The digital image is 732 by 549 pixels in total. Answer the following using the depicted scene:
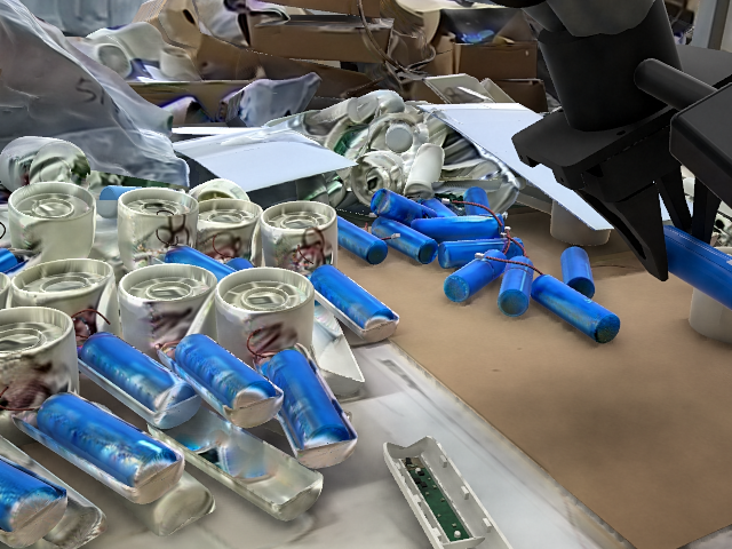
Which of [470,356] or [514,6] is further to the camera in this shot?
[470,356]

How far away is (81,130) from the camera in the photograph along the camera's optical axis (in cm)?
70.2

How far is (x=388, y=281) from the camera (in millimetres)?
588

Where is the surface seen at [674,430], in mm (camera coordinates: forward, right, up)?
(414, 167, -85)

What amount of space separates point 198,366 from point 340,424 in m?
0.09

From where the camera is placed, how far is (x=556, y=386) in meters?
0.45

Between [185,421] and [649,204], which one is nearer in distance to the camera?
[649,204]

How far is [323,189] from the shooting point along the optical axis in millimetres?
739

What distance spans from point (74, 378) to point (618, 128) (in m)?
0.29

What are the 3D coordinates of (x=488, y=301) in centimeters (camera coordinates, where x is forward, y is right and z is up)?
(56.3, 9.1, -2.0)

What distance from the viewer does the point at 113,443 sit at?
328mm

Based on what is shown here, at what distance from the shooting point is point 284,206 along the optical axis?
583 mm

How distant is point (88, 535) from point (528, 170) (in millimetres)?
484

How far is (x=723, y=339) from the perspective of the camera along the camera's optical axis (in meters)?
0.51

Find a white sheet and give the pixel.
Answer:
(244, 166)

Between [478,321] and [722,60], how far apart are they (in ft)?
0.77

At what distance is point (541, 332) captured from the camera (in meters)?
0.52

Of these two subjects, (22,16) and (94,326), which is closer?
(94,326)
